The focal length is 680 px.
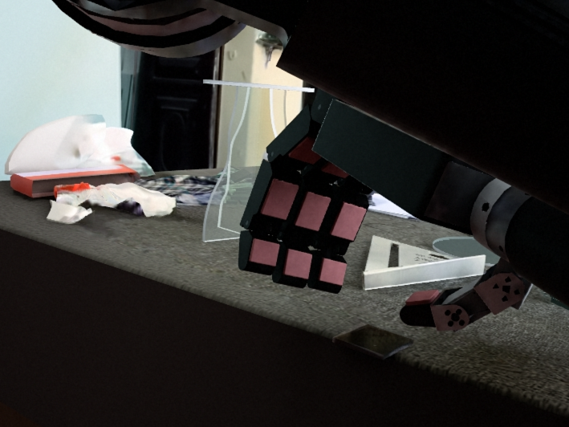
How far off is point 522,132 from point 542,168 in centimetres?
1.6

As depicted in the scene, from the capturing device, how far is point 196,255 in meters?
0.808

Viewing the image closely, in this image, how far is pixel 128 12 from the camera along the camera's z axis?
0.211 m

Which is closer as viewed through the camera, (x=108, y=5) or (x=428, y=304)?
(x=108, y=5)

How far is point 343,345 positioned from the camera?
0.555 m

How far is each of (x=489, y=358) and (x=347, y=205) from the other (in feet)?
0.555

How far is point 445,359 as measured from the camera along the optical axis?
1.792 feet

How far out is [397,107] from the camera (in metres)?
0.209

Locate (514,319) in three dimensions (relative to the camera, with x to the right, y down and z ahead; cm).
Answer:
(22.4, 10.3, 66.9)

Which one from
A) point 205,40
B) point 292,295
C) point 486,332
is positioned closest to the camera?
point 205,40

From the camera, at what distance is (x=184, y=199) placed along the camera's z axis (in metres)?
1.151

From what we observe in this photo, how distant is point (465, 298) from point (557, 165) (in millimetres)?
287

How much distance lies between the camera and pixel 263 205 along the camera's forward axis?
0.523 metres

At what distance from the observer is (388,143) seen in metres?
0.396

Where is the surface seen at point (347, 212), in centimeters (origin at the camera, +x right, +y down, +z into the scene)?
(5.2, -0.1, 55.7)

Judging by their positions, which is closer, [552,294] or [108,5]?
[108,5]

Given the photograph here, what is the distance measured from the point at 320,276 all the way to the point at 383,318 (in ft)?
0.365
